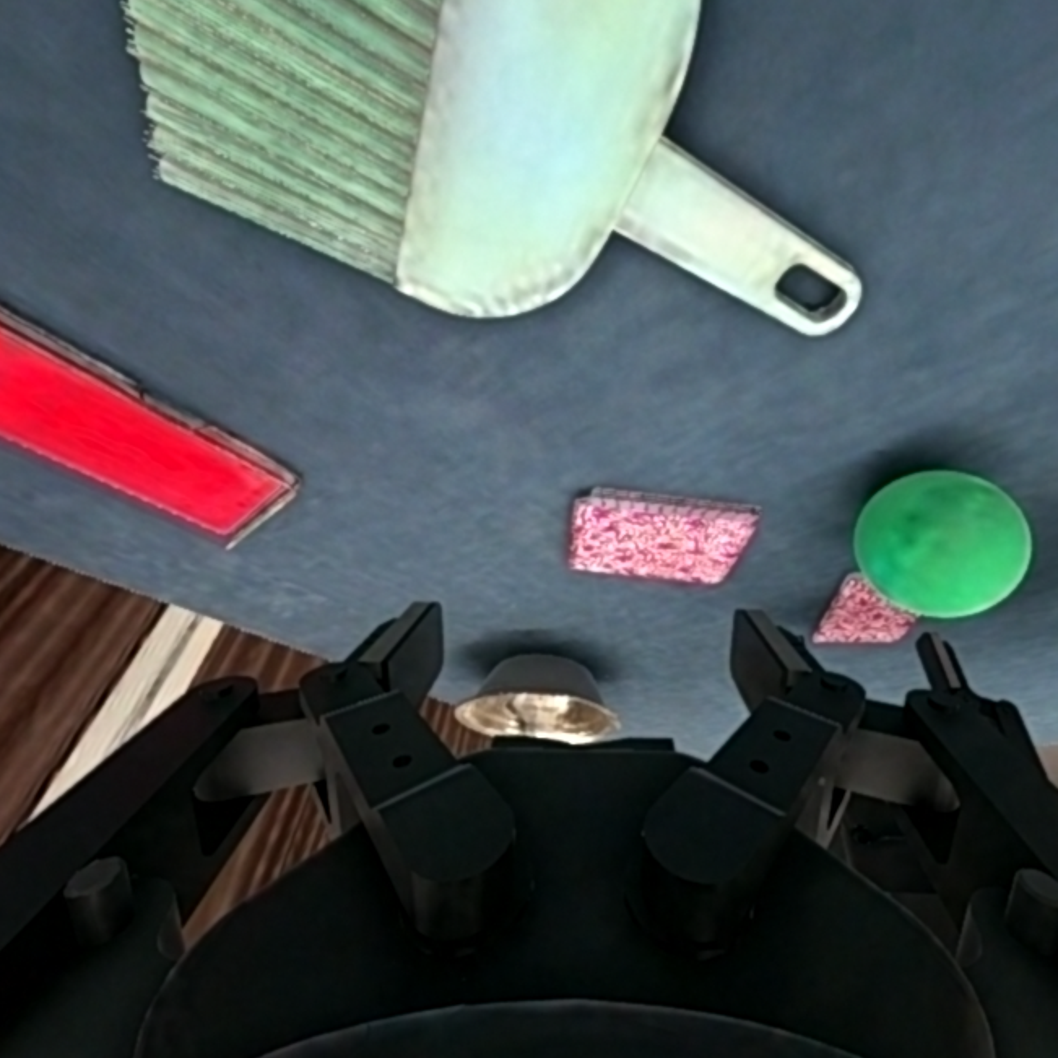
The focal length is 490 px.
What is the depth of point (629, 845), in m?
0.063
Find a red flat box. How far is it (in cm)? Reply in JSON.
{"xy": [225, 494], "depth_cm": 24.2}
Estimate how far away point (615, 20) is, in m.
0.106
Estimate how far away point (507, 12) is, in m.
0.106
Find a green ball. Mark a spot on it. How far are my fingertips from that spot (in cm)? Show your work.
Where the fingertips would meet: at (587, 631), depth ≈ 15.1 cm
Green ball: at (962, 540), depth ≈ 18.6 cm
Forward = object depth - fingertip depth = 18.6 - 15.1 = 3.5 cm
Right of the fingertips ≈ 14.0 cm
Down from the fingertips ≈ -2.5 cm
Total distance = √(forward² + right² + down²) = √(3.5² + 14.0² + (-2.5)²) = 14.6 cm
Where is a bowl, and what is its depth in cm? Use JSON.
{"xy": [506, 701], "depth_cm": 44.7}
